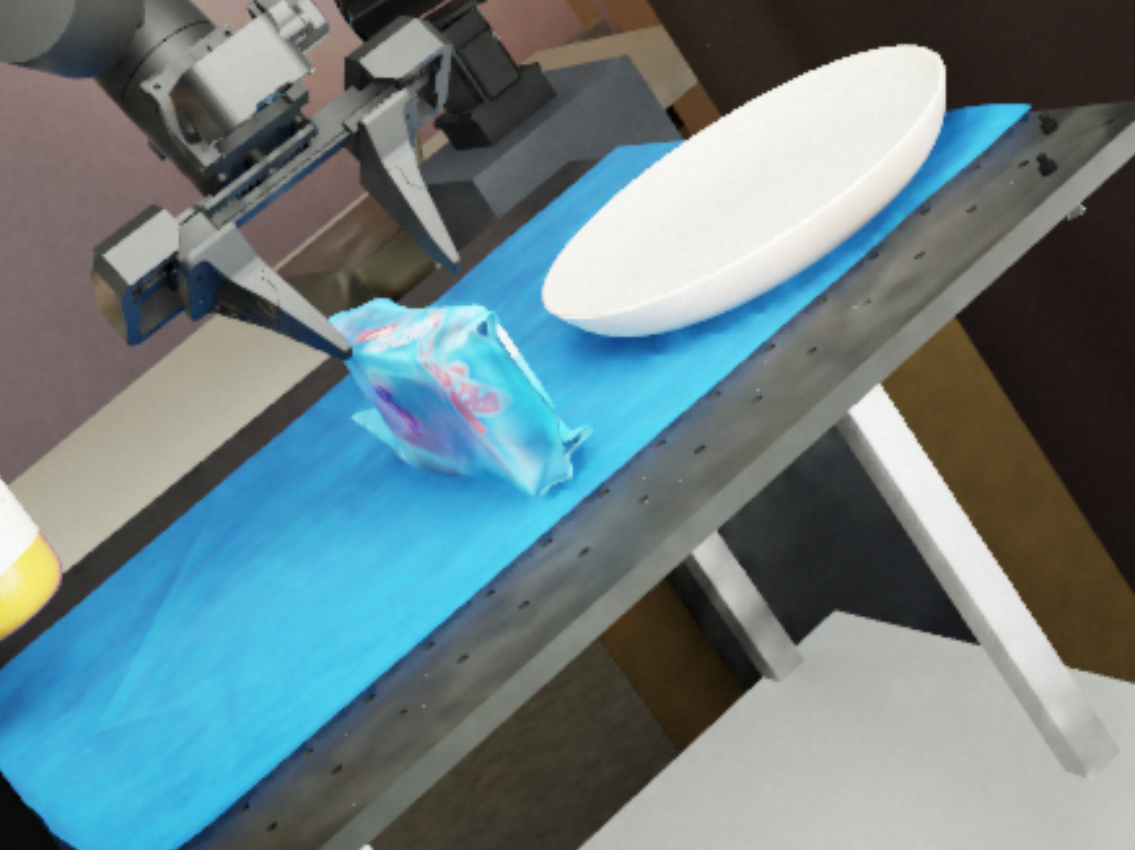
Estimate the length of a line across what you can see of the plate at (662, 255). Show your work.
Physical size ≈ 19.8 cm
Opposite edges: (567, 323), (945, 71)
Size in pixels = √((945 - 567)² + (323 - 71)²) = 454 px
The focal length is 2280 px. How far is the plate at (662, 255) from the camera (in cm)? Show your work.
Distance from the camera = focal length × physical size / size in pixels = 2280 × 19.8 / 454 = 99.4 cm
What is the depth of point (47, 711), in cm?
103.5
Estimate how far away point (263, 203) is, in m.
0.99
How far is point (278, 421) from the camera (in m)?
1.23
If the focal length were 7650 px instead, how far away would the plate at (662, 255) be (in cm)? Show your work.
Distance from the camera = focal length × physical size / size in pixels = 7650 × 19.8 / 454 = 333.6 cm
